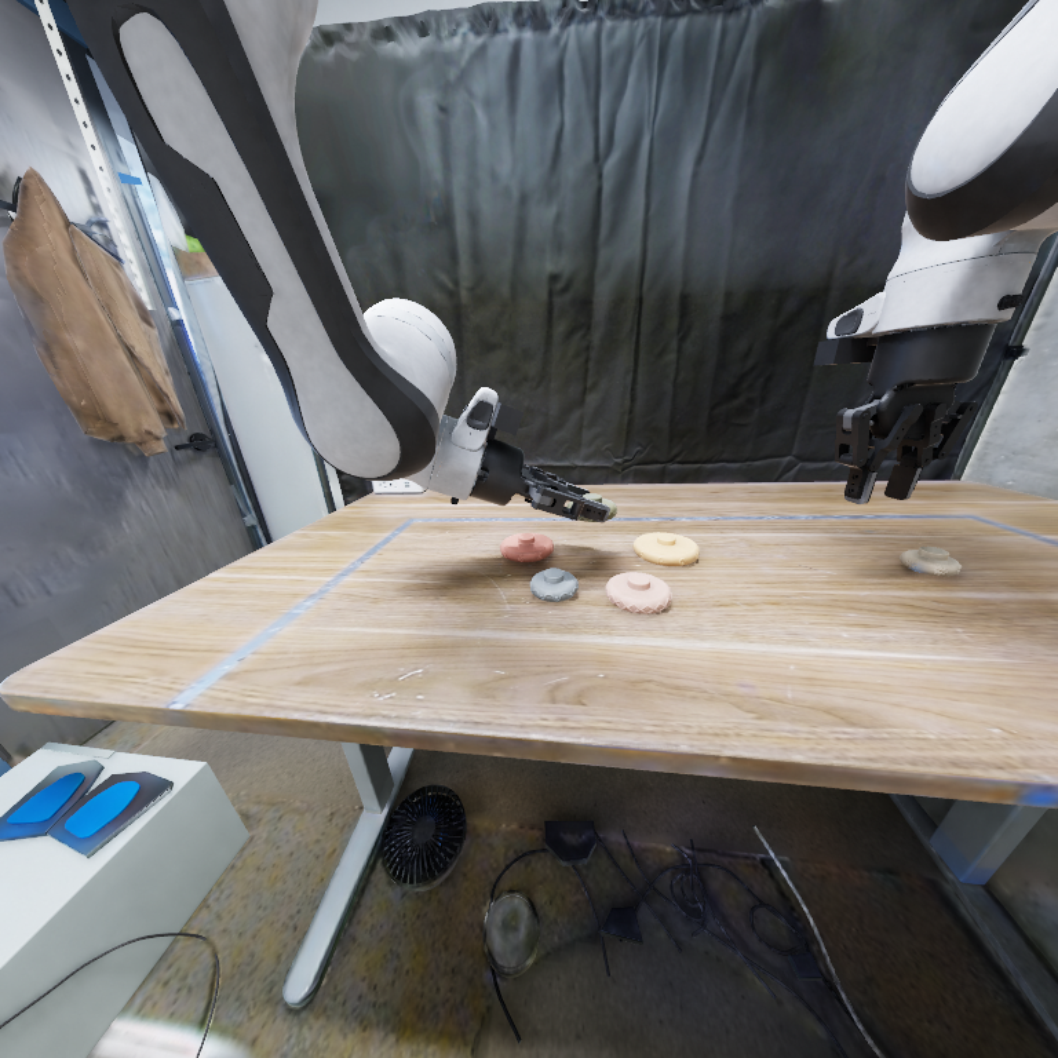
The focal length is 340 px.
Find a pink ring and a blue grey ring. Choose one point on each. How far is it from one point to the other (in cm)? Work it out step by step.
Pink ring: at (641, 591), depth ≈ 39.9 cm
Blue grey ring: at (550, 584), depth ≈ 42.1 cm
Gap across the image ≈ 10.5 cm
Depth gap = 42.1 - 39.9 = 2.2 cm
Total distance = √(gap across the image² + depth gap²) = √(10.5² + 2.2²) = 10.7 cm
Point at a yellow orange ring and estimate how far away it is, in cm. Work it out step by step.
Pixel: (668, 554)
Opposite edges: (633, 549), (699, 549)
Apparent size = 699 - 633 = 66 px
Actual size ≈ 9.2 cm
Distance from the camera = focal length · actual size / apparent size = 340 · 9.2 / 66 = 47.4 cm
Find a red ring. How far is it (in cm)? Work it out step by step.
Pixel: (513, 544)
Opposite edges: (500, 547), (553, 547)
Apparent size = 553 - 500 = 53 px
Actual size ≈ 8.2 cm
Distance from the camera = focal length · actual size / apparent size = 340 · 8.2 / 53 = 52.6 cm
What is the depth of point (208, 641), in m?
0.377
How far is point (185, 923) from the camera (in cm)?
78.9
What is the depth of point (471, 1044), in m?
0.628
